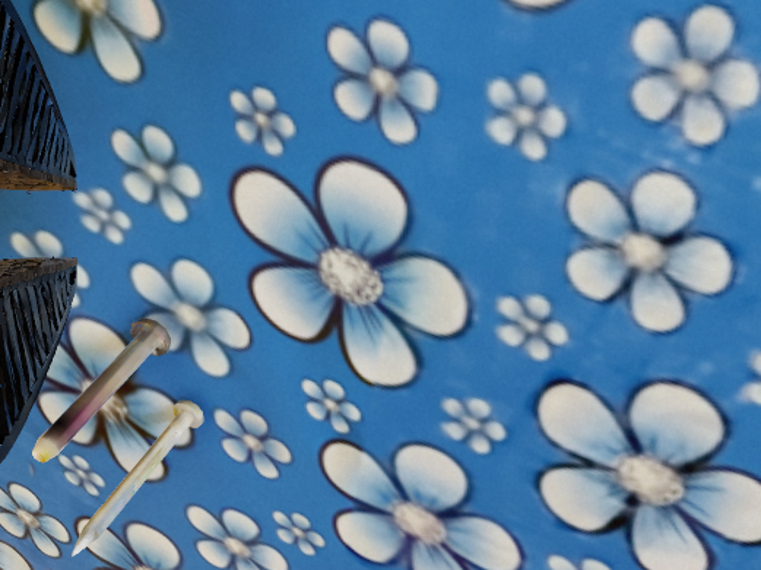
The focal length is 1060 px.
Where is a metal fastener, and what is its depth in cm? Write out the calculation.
Pixel: (101, 521)
Endpoints: (78, 535), (197, 404)
Apparent size = √((197 - 78)² + (535 - 404)²) = 177 px
Actual size ≈ 4.4 cm
Depth = focal length × actual size / apparent size = 1060 × 4.4 / 177 = 26.4 cm
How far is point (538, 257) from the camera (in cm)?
21.2
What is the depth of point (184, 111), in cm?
22.7
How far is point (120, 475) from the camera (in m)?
0.327
